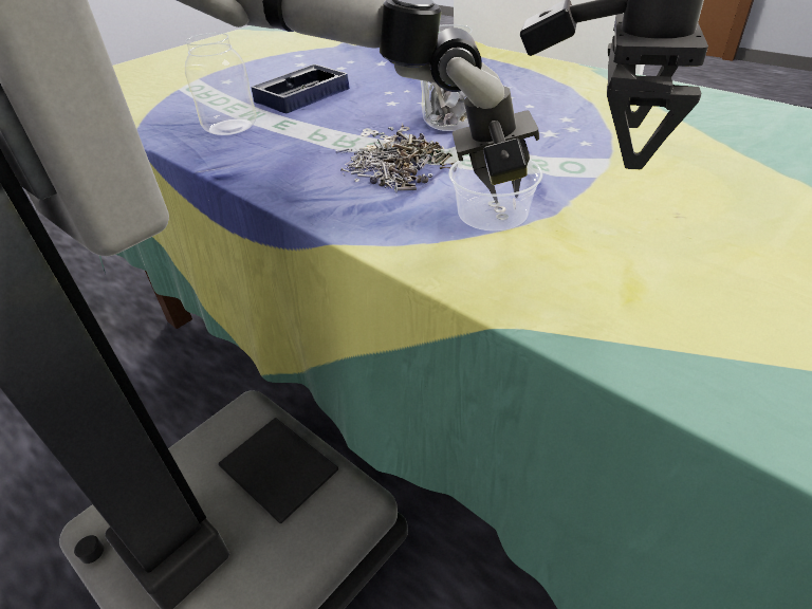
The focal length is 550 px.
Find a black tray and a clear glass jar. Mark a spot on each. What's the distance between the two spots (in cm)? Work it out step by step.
Black tray: at (289, 86), depth ≈ 118.5 cm
Clear glass jar: at (214, 66), depth ≈ 94.8 cm
Offset in the image plane ≈ 9.9 cm
Depth offset = 118.5 − 94.8 = 23.7 cm
Total distance = √(offset in the image plane² + depth offset²) = √(9.9² + 23.7²) = 25.7 cm
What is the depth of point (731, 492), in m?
0.485
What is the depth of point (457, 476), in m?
0.832
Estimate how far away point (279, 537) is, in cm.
98.7
